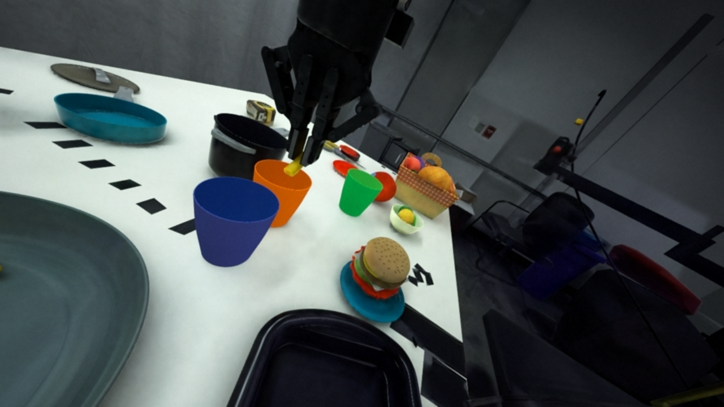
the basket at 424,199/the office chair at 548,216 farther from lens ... office chair
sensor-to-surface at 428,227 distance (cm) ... 58.6
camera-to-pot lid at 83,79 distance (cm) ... 40.1
